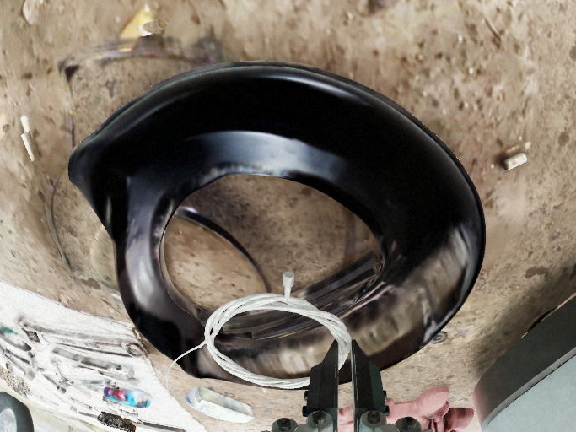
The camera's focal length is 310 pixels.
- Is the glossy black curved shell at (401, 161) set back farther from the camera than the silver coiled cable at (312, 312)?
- Yes.
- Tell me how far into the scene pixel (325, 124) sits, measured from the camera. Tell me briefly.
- In camera coordinates, pixel (325, 124) has a depth of 164 mm.
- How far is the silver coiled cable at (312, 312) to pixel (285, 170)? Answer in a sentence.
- As the crow flies, the silver coiled cable at (312, 312) to pixel (285, 170) is 84 mm.
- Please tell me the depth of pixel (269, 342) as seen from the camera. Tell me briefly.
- By my estimate, pixel (269, 342) is 276 mm from the camera.
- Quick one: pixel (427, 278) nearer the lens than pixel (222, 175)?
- No.
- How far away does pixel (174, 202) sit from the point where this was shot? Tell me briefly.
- Pixel (174, 202) is at a depth of 201 mm.
